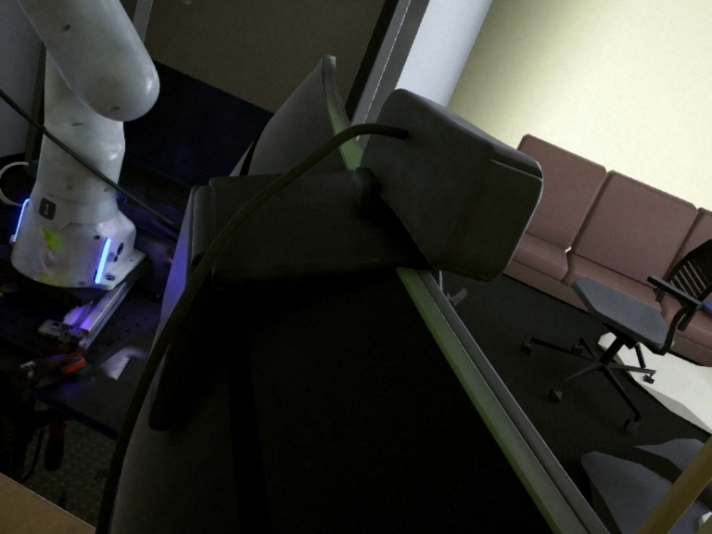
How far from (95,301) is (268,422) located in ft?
3.035

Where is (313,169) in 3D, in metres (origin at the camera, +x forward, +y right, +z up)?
(0.258, -0.017, 0.040)

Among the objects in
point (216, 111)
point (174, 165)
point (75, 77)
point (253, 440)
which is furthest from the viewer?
point (174, 165)

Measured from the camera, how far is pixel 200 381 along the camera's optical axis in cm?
19.4

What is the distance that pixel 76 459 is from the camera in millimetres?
1695

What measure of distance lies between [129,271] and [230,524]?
98.7 cm

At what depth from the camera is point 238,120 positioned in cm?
121.9

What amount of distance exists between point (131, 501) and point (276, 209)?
10.2cm

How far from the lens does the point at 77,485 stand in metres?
1.627

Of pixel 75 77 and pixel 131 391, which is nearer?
pixel 75 77

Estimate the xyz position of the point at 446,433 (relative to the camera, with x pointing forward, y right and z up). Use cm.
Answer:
(12.4, 1.8, -3.2)

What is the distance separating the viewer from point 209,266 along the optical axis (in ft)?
0.533

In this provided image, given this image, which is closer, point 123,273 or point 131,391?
point 131,391

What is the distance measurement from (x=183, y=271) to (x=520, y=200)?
0.098 m

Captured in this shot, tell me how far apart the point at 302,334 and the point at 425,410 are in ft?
0.163

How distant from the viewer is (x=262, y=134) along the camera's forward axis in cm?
37.1

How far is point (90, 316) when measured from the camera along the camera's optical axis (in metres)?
0.947

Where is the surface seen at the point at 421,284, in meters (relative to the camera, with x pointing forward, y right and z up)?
(0.170, 0.017, -0.005)

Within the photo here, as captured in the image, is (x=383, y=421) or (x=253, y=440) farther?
(x=253, y=440)

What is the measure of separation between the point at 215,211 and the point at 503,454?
0.405ft

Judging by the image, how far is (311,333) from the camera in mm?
167

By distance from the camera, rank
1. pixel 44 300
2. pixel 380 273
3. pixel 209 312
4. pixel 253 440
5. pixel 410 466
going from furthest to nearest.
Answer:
pixel 44 300 > pixel 209 312 > pixel 380 273 > pixel 253 440 > pixel 410 466

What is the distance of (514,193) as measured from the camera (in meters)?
0.141
